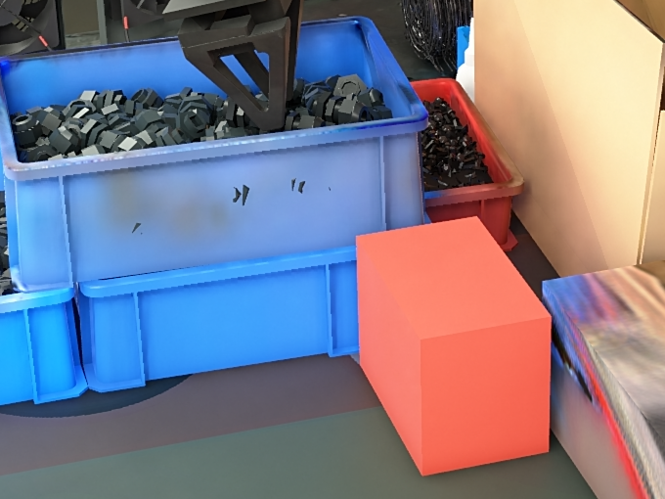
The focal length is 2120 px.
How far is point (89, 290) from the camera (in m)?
1.324
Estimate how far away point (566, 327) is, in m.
1.240
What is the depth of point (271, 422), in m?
1.318
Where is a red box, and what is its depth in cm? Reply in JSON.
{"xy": [493, 358], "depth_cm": 123.6}
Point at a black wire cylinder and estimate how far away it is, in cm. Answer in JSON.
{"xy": [431, 26], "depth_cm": 175.2}
